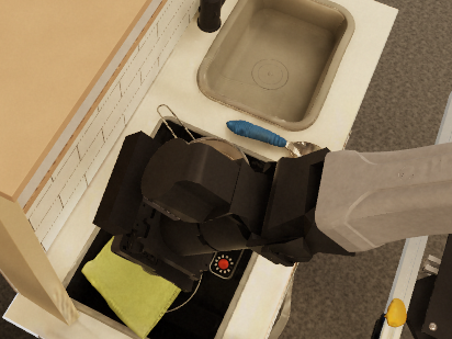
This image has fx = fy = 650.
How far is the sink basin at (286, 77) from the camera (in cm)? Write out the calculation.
Physical size ≈ 17.7 cm
Edges: (220, 29), (334, 77)
Apparent size = √((334 − 220)² + (77 − 29)²) = 124 px
Distance from the camera = focal length × physical size ÷ apparent size = 650 × 17.7 ÷ 124 = 92.8 cm
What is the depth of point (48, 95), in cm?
38.4
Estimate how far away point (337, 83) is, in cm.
90.5
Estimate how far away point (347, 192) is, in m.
0.463
